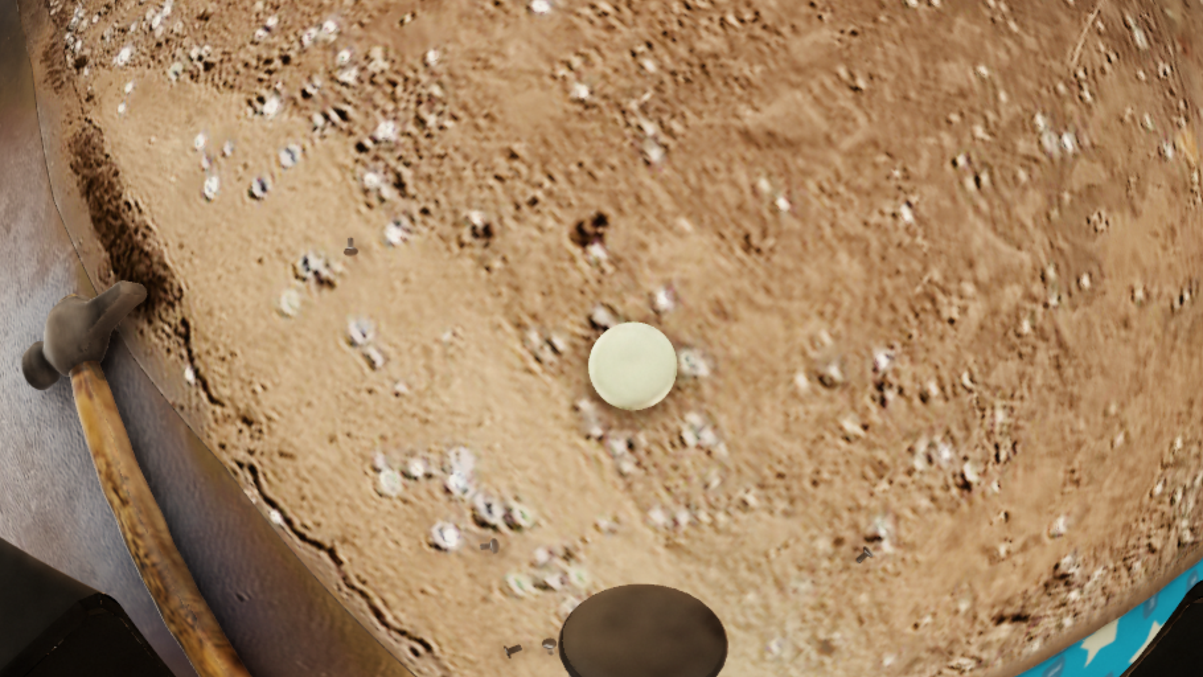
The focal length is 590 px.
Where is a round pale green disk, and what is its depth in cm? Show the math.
Position in the image: (633, 382)
Edges: (588, 366), (676, 366)
Size in the image = 676 - 588 = 88 px
Physical size ≈ 3.5 cm
Distance from the camera = focal length · physical size / size in the image = 590 · 3.5 / 88 = 23.5 cm
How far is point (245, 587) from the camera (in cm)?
20.2
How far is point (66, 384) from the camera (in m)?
0.20
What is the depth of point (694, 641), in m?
0.08
